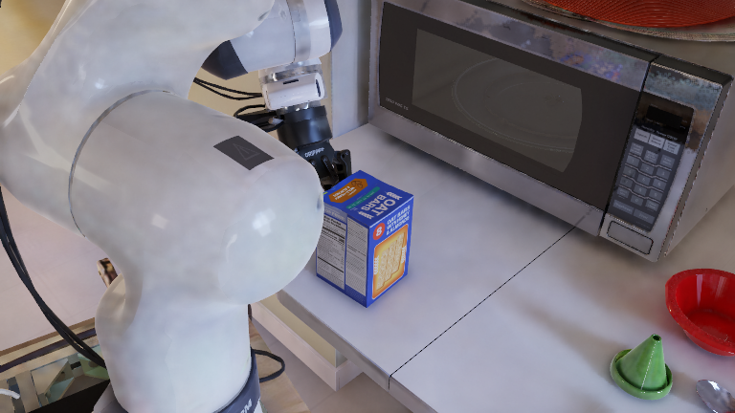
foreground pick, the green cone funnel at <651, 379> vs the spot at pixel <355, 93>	the green cone funnel at <651, 379>
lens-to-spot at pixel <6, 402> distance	0.689 meters
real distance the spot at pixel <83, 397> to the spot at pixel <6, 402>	0.086 meters
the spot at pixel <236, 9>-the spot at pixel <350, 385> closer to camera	the spot at pixel <236, 9>
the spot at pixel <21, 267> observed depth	0.459 meters
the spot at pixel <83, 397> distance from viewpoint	0.680 meters
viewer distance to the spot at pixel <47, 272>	1.975 meters
